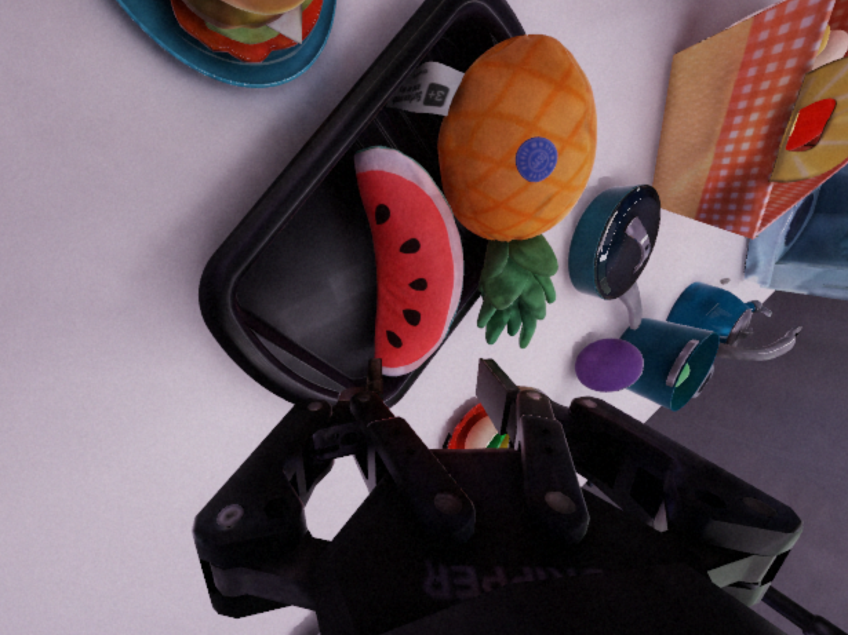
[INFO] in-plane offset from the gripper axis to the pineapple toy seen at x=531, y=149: right by 1.8 in; up by 4.3 in
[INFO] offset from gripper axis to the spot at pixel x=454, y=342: right by 1.7 in; down by 1.0 in
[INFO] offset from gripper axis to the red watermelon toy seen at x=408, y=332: left by 0.3 in; up by 0.5 in
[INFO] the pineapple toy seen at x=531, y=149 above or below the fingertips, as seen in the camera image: above
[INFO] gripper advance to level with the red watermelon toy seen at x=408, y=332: 1.2 in
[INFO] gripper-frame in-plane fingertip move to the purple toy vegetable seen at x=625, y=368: right by 10.3 in; down by 3.2 in
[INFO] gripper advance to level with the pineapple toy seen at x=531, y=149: 0.7 in
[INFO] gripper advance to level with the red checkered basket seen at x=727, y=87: 6.7 in
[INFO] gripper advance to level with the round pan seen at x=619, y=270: 6.4 in
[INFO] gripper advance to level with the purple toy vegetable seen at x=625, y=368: 6.8 in
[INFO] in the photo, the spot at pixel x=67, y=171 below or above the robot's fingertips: above
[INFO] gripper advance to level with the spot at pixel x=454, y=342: 4.4 in
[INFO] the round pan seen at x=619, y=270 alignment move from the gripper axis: right by 8.6 in; up by 1.2 in
